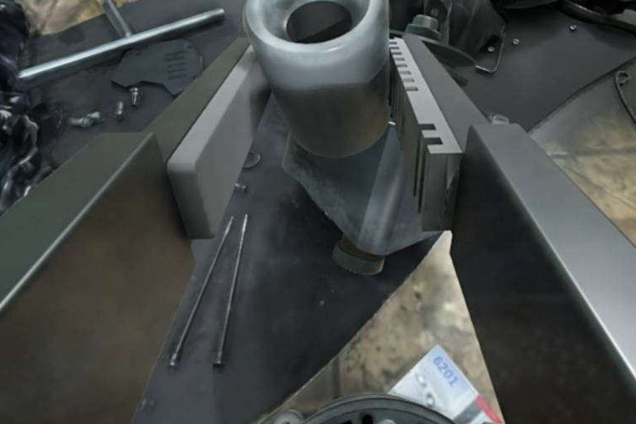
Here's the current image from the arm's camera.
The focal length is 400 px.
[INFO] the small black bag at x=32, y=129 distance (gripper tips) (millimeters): 339
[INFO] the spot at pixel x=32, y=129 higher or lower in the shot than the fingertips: lower
